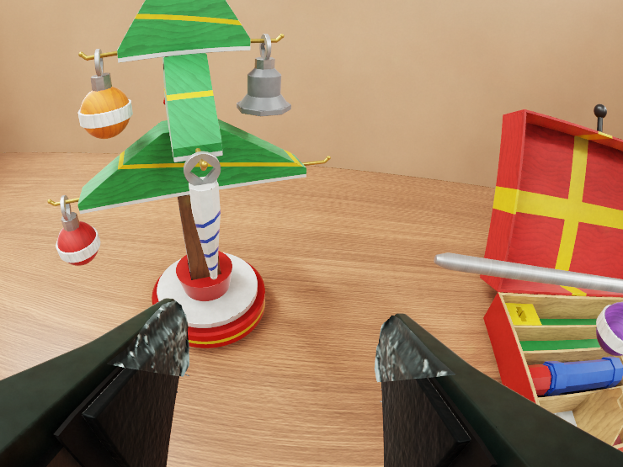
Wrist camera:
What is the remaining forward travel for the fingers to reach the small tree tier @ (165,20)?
Around 139 millimeters.
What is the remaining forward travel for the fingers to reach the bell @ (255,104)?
Around 171 millimeters.
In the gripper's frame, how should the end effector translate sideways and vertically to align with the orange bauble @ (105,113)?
117 millimeters left; 43 millimeters up.
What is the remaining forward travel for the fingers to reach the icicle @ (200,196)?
Around 88 millimeters.
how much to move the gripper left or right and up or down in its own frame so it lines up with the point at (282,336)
15 millimeters left; 168 millimeters down.
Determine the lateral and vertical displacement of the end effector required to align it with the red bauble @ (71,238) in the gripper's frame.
170 millimeters left; 46 millimeters down.
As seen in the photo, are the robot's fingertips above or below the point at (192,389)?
Above.
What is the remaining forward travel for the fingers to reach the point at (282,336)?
Around 158 millimeters.
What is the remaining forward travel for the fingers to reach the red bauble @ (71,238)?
Around 124 millimeters.
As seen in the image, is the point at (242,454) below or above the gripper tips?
Below.
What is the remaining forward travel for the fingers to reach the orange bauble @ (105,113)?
Around 125 millimeters.
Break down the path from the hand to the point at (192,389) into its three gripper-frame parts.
87 millimeters left; 172 millimeters down; 95 millimeters forward.
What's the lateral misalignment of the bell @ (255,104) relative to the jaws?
28 millimeters left.
